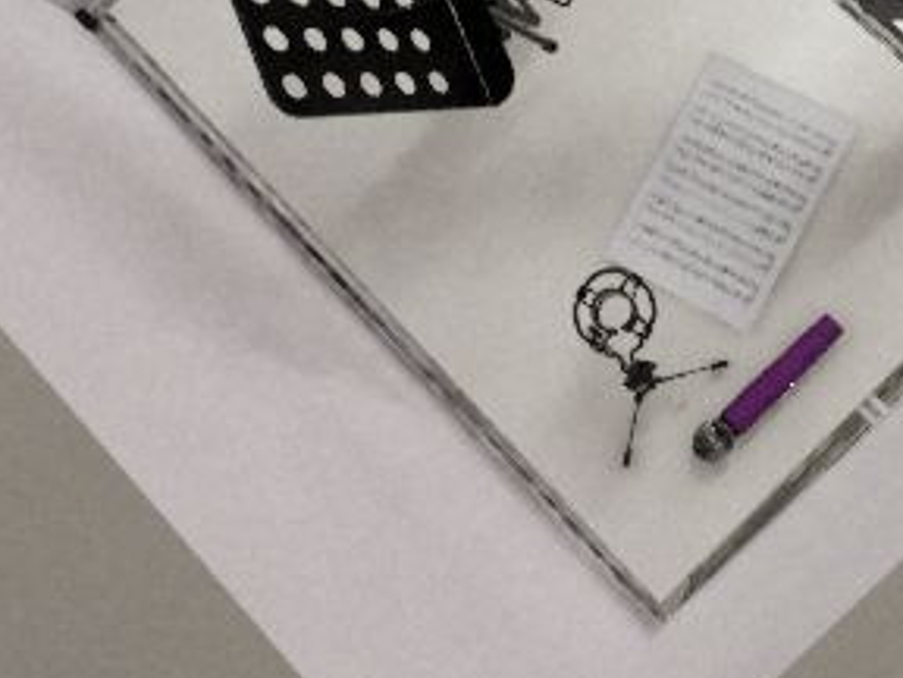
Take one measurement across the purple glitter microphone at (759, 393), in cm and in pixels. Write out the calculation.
Real size ≈ 24.0 cm
Edge pixels: (696, 457), (833, 320)
Apparent size = √((833 − 696)² + (457 − 320)²) = 194 px
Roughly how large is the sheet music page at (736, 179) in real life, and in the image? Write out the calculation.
Real size ≈ 29.9 cm
Edge pixels: (675, 295), (783, 91)
Apparent size = √((783 − 675)² + (295 − 91)²) = 231 px
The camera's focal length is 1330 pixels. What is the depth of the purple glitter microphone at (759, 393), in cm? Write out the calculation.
Depth = focal length × real size ÷ apparent size = 1330 × 24.0 ÷ 194 = 164.5 cm
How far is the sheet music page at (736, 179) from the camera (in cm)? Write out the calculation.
Depth = focal length × real size ÷ apparent size = 1330 × 29.9 ÷ 231 = 172.2 cm
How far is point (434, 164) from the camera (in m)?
1.767
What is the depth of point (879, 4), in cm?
135.0
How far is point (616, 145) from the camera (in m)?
1.743
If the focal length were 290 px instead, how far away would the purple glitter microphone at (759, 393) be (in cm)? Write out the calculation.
Depth = focal length × real size ÷ apparent size = 290 × 24.0 ÷ 194 = 35.9 cm
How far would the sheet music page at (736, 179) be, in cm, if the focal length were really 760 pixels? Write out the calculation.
Depth = focal length × real size ÷ apparent size = 760 × 29.9 ÷ 231 = 98.4 cm
